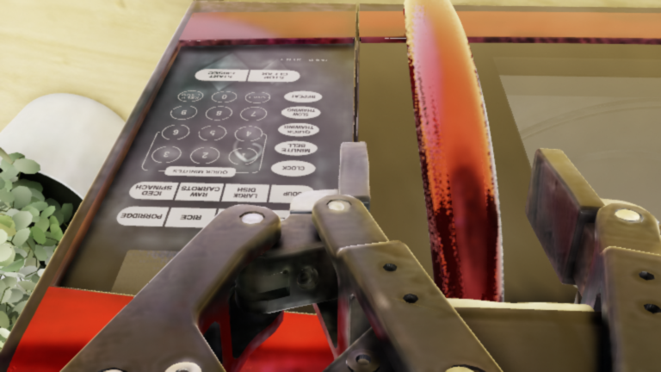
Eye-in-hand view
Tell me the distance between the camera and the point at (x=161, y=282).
Estimated at 10.1 centimetres.
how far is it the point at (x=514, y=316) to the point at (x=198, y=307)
Roughly 5.3 centimetres.
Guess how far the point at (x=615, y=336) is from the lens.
That's 8.4 centimetres.
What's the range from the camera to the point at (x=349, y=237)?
The depth is 11.3 centimetres.
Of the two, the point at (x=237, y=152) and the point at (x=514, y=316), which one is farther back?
The point at (x=237, y=152).
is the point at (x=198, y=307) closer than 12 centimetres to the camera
Yes.
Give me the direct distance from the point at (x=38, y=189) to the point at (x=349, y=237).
My estimate is 30.6 centimetres.
